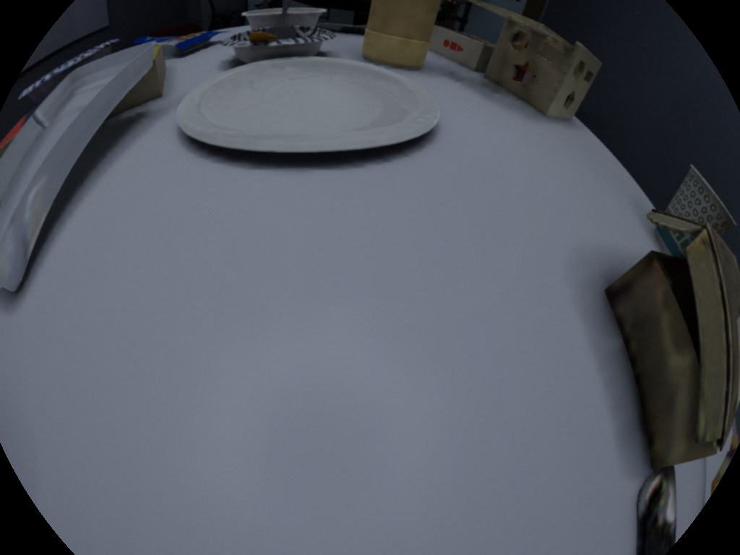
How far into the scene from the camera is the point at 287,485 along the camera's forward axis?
6.8 centimetres

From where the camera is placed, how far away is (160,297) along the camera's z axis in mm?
92

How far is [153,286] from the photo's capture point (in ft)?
0.308

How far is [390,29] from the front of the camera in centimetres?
25.4

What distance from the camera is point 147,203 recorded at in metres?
0.117

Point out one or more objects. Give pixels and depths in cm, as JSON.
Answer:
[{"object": "white paper plate", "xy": [345, 94], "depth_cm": 21.3}, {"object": "white tray", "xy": [136, 63], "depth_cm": 11.9}, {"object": "blue snack bag", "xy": [175, 43], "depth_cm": 27.5}, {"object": "brown cardboard box", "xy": [664, 318], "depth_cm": 9.0}, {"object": "wooden shape sorter cube", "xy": [564, 77], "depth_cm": 26.5}]

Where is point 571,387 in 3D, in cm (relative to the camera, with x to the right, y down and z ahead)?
(9.4, 5.1, 9.9)

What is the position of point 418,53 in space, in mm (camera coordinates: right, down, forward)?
(64, -299, 284)

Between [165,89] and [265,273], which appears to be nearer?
[265,273]

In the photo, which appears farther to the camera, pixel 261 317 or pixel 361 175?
pixel 361 175

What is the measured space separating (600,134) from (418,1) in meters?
1.764

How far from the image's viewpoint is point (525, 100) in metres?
0.343

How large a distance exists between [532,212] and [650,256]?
8.5cm

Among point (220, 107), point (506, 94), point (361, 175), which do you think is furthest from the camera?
point (506, 94)

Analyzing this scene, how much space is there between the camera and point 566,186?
0.200 meters

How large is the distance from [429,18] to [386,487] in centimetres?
43.9

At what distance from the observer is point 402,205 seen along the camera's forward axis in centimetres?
14.1

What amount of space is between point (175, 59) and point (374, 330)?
543mm
